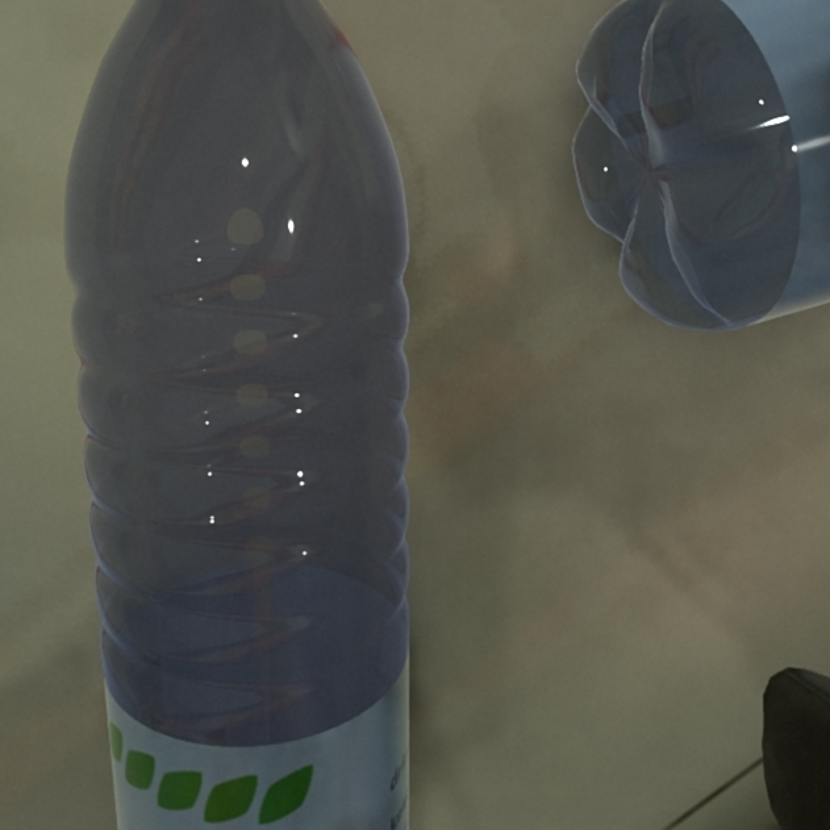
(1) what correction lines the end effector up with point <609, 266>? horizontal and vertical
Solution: Right by 0.078 metres and up by 0.018 metres
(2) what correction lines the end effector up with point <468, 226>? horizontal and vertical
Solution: Right by 0.036 metres and up by 0.030 metres
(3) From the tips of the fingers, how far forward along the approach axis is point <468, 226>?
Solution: 0.153 metres
